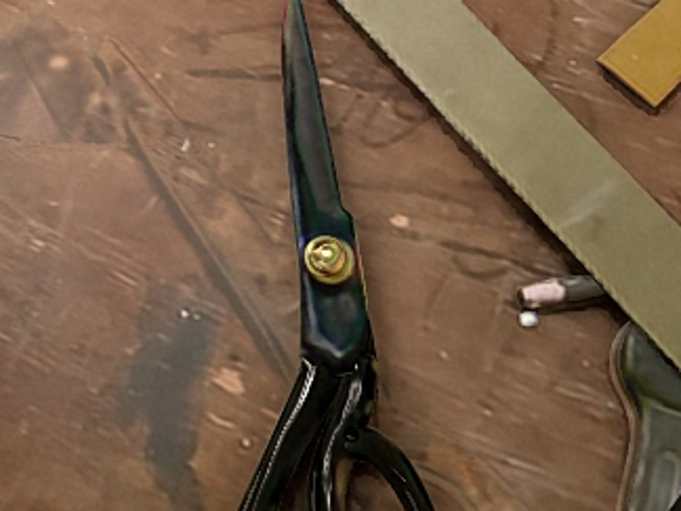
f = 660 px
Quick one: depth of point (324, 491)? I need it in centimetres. approx. 19.6 centimetres
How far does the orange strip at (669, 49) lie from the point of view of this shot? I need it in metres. approx. 0.274 metres
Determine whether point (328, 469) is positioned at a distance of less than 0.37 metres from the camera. yes
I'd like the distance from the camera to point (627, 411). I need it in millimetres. approx. 227 millimetres
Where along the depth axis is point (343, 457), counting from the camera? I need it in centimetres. approx. 20.0 centimetres
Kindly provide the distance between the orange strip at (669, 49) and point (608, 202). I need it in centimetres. approx. 7.8 centimetres
